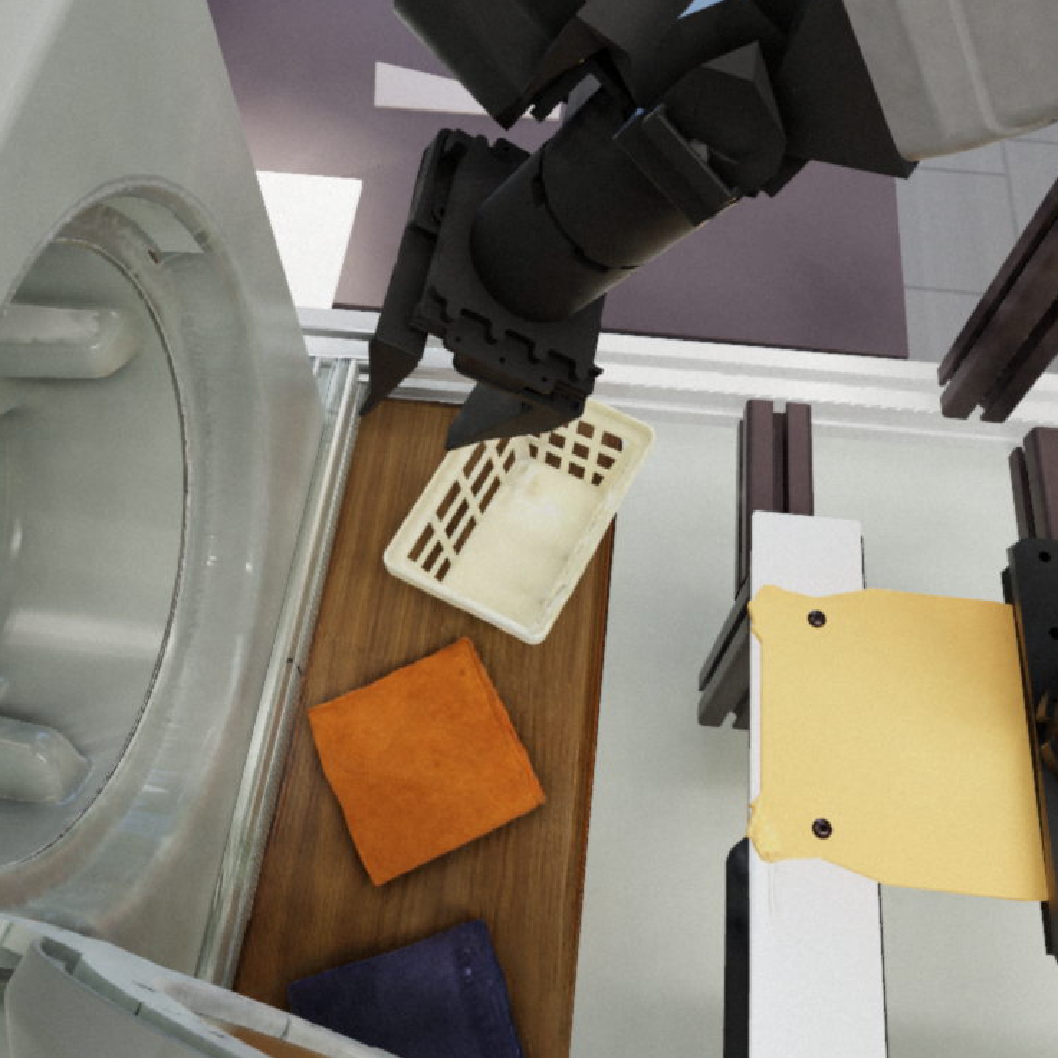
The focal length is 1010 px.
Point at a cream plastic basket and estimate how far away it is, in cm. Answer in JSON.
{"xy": [526, 582], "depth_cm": 61.0}
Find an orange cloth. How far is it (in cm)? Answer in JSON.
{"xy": [417, 762], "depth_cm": 54.8}
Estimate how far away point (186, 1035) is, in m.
0.22
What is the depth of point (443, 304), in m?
0.39
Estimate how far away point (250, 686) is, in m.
0.52
